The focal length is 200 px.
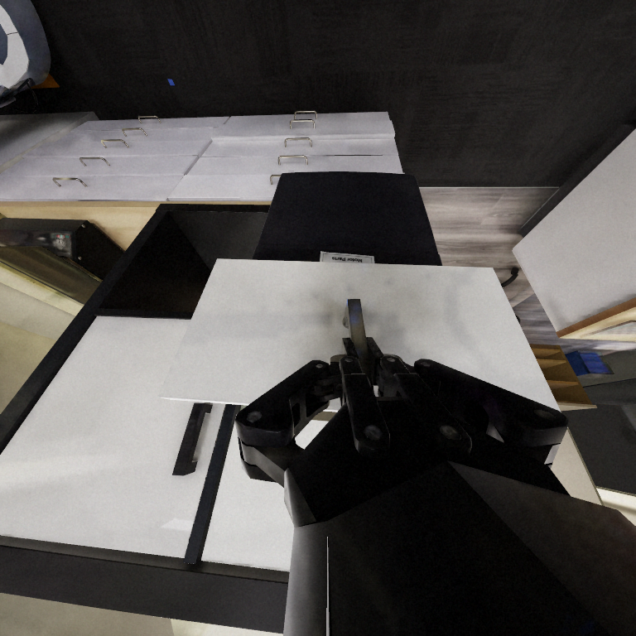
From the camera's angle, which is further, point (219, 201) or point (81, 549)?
point (219, 201)

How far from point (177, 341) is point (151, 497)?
0.770ft

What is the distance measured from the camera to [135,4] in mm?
803

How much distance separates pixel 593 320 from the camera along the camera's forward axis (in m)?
1.033

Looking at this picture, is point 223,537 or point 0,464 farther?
point 0,464

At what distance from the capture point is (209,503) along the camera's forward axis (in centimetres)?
26.8

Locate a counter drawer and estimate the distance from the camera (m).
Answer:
(51, 193), 0.695 m

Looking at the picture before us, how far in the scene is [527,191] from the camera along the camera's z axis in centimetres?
129.0

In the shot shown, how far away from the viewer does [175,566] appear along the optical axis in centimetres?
24.0

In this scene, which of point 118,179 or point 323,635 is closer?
point 323,635

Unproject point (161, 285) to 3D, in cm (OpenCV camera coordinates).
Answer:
(-45.6, -9.6, 58.5)

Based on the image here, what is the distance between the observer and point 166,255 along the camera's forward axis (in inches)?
23.51

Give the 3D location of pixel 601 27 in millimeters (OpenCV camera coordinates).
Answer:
(1093, -1119, 771)

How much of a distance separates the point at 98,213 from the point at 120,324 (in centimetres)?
55.5

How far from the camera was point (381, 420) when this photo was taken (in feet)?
0.234

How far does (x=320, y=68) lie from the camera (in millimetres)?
910

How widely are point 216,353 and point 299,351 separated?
0.257ft

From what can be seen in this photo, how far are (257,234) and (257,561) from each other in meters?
0.702
